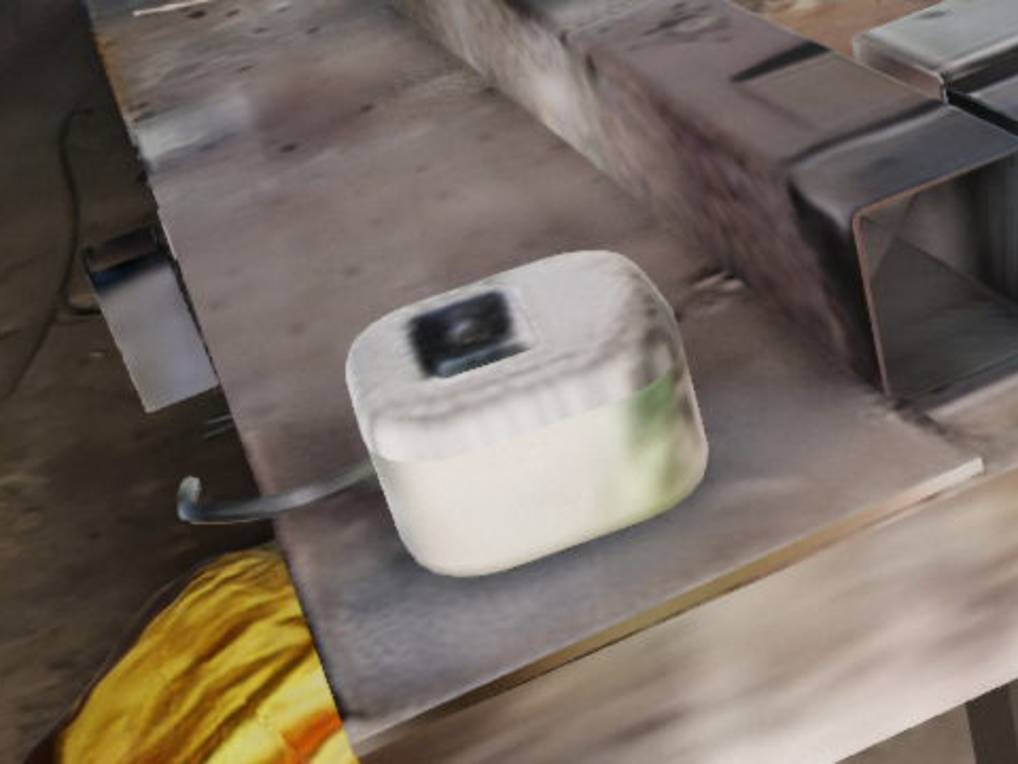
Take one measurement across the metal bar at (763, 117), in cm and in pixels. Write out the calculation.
True size ≈ 5.7 cm
Opposite edges: (675, 228), (822, 44)
Apparent size = sqrt((822 - 675)^2 + (228 - 44)^2) = 236 px
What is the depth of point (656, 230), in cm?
41.6
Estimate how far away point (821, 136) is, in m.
0.34
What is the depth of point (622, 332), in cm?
29.6
